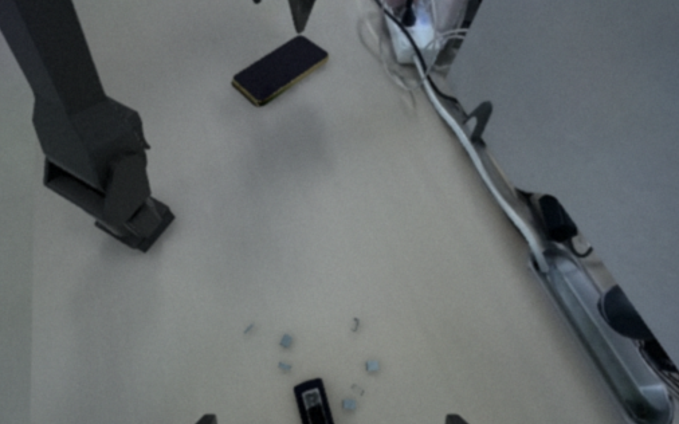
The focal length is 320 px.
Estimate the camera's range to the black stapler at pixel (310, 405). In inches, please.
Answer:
12.1 in
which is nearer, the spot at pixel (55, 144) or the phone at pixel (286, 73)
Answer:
the spot at pixel (55, 144)
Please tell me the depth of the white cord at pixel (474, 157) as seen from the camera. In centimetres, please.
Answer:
49.6 cm
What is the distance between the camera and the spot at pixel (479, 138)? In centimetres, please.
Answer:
50.2 cm
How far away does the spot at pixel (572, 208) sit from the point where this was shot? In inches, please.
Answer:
15.3 in
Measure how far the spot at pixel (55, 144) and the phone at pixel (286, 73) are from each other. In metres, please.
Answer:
0.352 m
